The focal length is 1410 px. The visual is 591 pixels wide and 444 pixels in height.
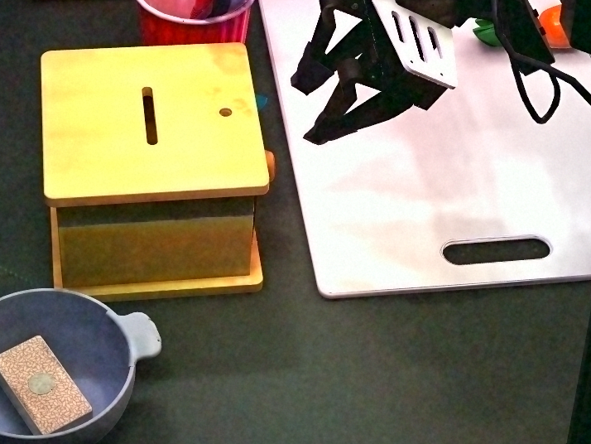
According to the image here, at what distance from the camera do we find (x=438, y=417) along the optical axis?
94.5 cm

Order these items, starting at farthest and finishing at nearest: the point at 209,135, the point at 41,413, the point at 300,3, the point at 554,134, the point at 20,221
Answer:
the point at 300,3 → the point at 554,134 → the point at 20,221 → the point at 209,135 → the point at 41,413

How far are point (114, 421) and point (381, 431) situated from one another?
17.8cm

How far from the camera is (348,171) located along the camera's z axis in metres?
1.096

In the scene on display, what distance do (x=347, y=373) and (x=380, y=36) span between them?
230 millimetres

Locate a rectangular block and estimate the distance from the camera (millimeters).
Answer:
(28, 368), 917 millimeters

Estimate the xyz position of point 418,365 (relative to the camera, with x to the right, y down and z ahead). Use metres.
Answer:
(0.085, 0.099, 0.975)

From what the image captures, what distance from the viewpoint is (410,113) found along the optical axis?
45.09 inches

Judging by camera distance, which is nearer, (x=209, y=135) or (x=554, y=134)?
(x=209, y=135)

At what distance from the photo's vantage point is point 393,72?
35.15 inches

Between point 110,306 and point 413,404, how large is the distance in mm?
224

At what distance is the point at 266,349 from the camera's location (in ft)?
3.205

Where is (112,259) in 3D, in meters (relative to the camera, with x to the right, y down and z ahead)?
(-0.128, 0.026, 0.979)

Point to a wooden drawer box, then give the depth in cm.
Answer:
(189, 192), 92.7 cm

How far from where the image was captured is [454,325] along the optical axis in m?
1.002

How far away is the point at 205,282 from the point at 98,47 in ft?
0.939

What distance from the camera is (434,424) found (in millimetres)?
941

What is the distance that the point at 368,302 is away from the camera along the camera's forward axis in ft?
3.319

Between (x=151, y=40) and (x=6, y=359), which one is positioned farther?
(x=151, y=40)
